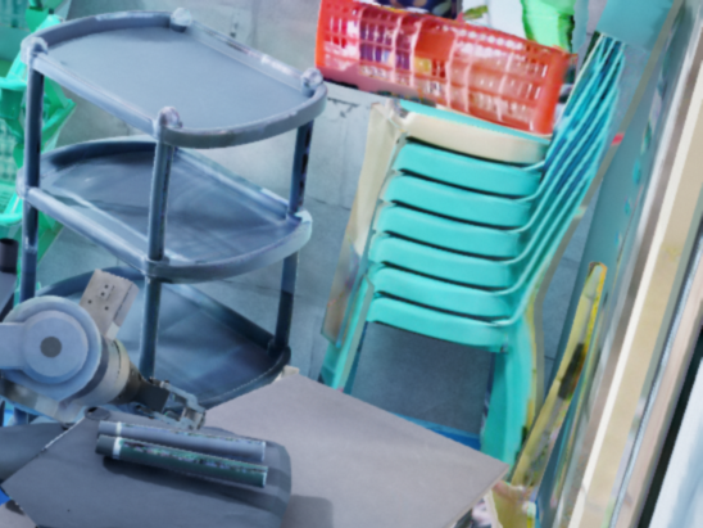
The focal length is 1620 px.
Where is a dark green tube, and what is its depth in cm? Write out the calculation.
Pixel: (222, 468)
Opposite edges: (96, 443), (265, 477)
Span in pixels = sqrt((265 - 96)^2 + (477 - 443)^2) = 172 px
True span ≈ 20.3 cm
Depth = focal length * true span / span in pixels = 1620 * 20.3 / 172 = 191.2 cm
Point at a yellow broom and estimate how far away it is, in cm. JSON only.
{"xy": [513, 495], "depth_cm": 261.6}
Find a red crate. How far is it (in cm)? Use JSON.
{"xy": [359, 31], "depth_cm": 243.0}
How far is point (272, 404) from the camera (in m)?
2.220
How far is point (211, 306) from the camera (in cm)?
274.5
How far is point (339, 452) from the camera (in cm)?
213.5
